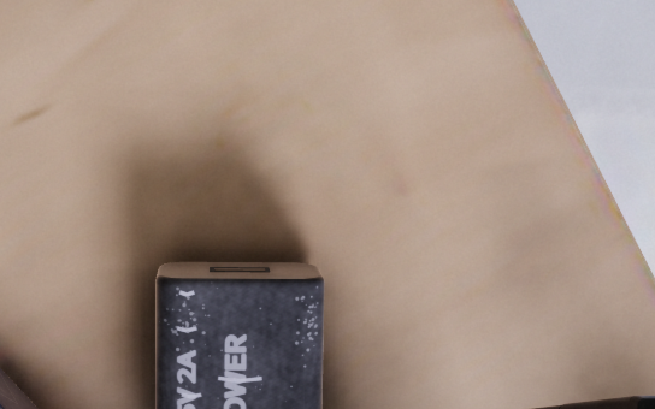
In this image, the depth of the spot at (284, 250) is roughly 25.9 centimeters.
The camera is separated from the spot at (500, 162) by 26.2 centimeters.
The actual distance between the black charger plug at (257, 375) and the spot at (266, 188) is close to 4.3 centimeters.
